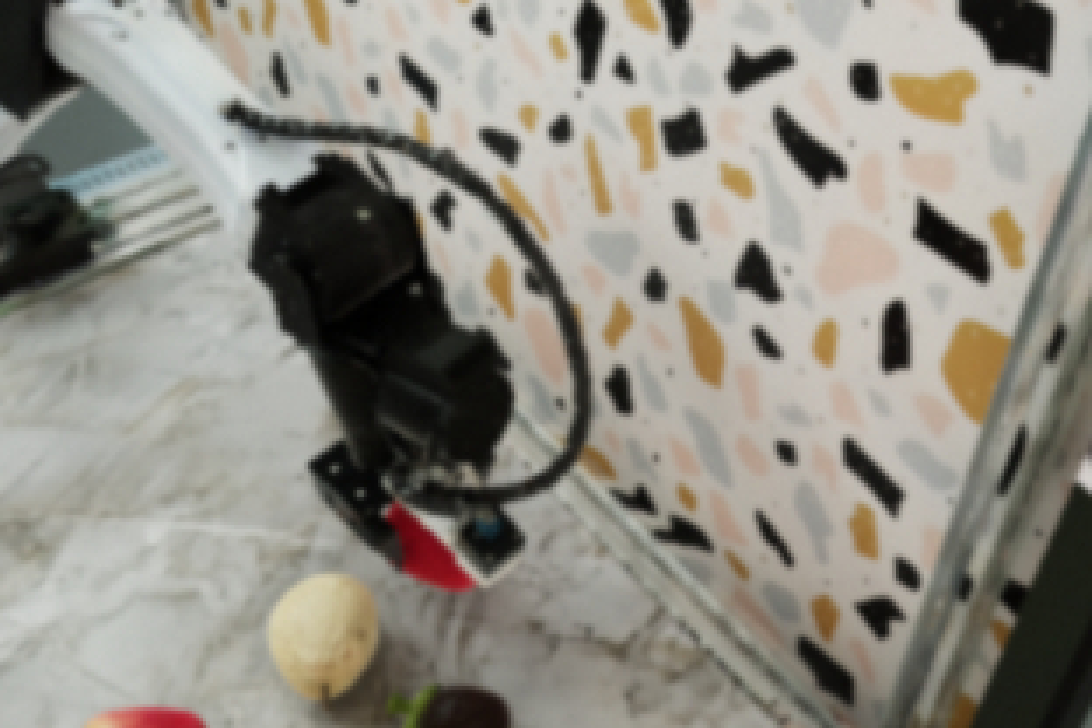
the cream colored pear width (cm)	7.0
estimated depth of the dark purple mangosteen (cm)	92.3
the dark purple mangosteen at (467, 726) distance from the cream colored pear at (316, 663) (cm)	10.9
